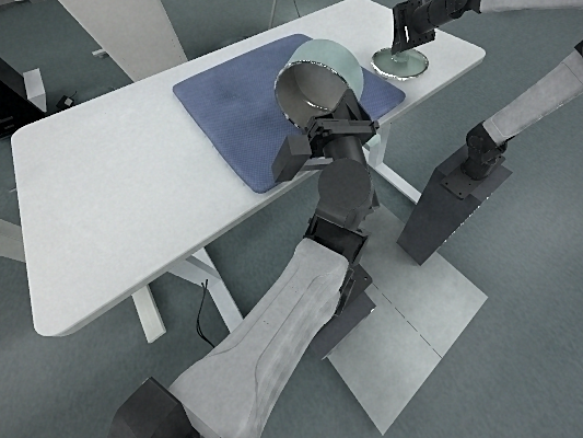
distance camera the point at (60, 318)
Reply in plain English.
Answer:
Somewhere near 47.4 cm.
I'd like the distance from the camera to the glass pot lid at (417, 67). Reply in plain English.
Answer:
Around 58.6 cm.
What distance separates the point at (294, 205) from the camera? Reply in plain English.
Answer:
Roughly 135.4 cm.
